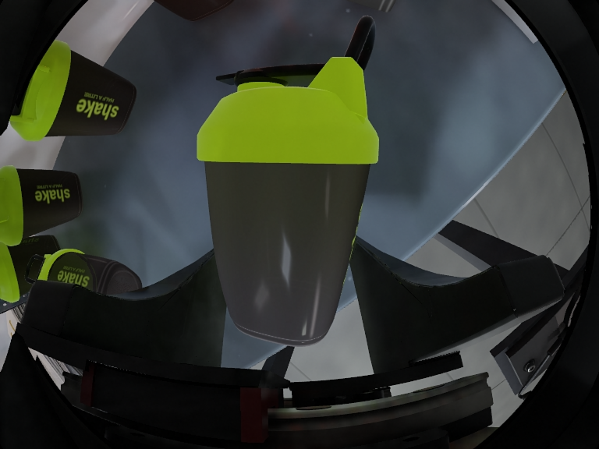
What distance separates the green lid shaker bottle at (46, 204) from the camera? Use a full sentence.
From the viewpoint of this photo, the green lid shaker bottle at (46, 204) is 17.7 centimeters away.
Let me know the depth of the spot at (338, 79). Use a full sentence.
Seen from the camera, the spot at (338, 79) lies at a depth of 8.7 centimeters.
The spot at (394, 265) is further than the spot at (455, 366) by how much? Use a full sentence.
Along the optical axis, the spot at (394, 265) is offset behind the spot at (455, 366) by 2.6 centimeters.
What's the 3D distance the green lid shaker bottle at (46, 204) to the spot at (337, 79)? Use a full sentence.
The distance from the green lid shaker bottle at (46, 204) to the spot at (337, 79) is 30.0 centimeters.
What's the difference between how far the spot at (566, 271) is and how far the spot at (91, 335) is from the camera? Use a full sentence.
Relative to the camera, the spot at (566, 271) is deeper than the spot at (91, 335) by 13.9 centimeters.
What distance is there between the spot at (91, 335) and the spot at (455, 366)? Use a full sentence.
The real-world distance between the spot at (91, 335) and the spot at (455, 366) is approximately 10.5 centimeters.
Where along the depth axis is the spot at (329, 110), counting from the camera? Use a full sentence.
By my estimate, the spot at (329, 110) is 8.4 centimeters from the camera.
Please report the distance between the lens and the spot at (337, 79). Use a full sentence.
Seen from the camera, the spot at (337, 79) lies at a depth of 8.7 centimeters.
